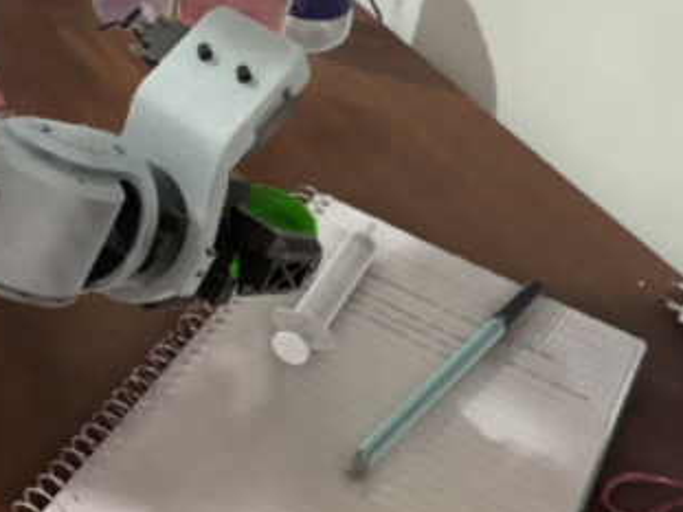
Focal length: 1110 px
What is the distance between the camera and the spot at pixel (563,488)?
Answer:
About 531 millimetres.
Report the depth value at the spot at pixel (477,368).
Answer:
About 576 millimetres.
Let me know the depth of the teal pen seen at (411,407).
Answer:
About 539 millimetres.
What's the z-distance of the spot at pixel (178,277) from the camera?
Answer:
About 420 millimetres.
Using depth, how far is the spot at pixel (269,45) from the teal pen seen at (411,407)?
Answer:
About 200 millimetres.
